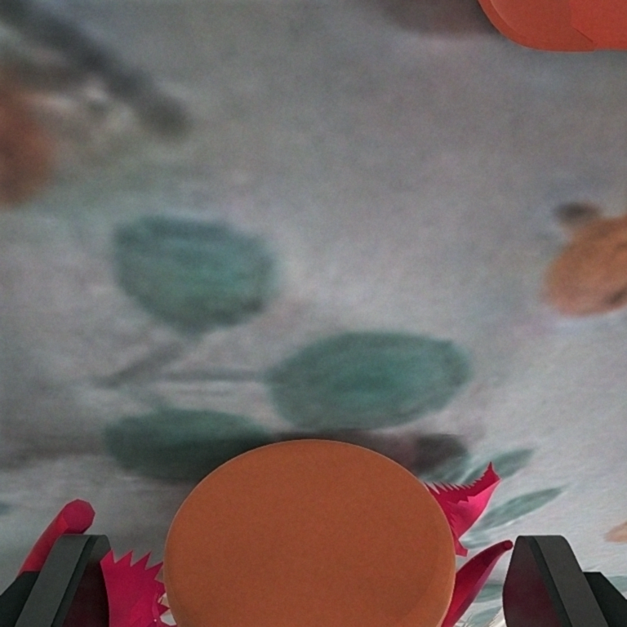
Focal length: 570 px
(1) Along the viewing direction, how far away is the feather shuttlecock near column 303, row 520 (cm)? Number only.
Solution: 9.3
(2) Between point column 203, row 294 and the feather shuttlecock near column 303, row 520, what's the distance (cm)? Number only.
Solution: 4.1
(3) Point column 230, row 239 — depth (cm)? Number only.
Solution: 7.5
(4) Quick one: depth of point column 4, row 432 (cm)? Number only.
Solution: 10.2
(5) How far do you reckon point column 230, row 239 is from point column 185, row 540 (cm)? Number only.
Solution: 4.9
(6) distance from camera to point column 442, row 205 (cm)? Number only.
Solution: 7.4
(7) depth of point column 203, row 294
In cm, please. Number only.
Solution: 8.2
(8) From point column 500, row 246, how far is point column 4, row 432 (cm)? Number only.
Solution: 9.0
